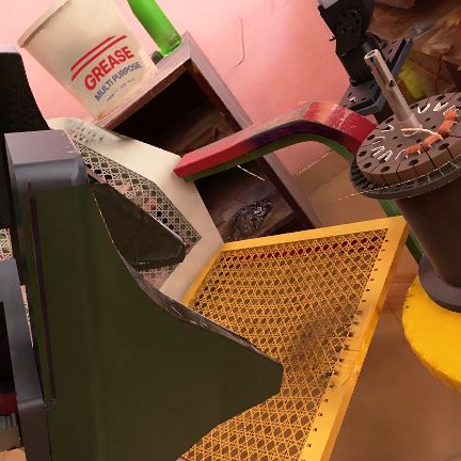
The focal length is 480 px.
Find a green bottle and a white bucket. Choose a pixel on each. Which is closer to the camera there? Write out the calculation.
Green bottle: at (145, 15), depth ≈ 139.2 cm
White bucket: at (121, 62), depth ≈ 121.7 cm
Compare the depths: 121.7 < 139.2
Closer: white bucket
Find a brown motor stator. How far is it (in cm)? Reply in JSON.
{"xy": [456, 127], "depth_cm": 46.3}
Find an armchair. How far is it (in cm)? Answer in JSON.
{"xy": [211, 252], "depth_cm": 97.7}
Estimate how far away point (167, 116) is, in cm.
178.5
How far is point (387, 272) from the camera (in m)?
0.634
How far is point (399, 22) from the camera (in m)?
1.471
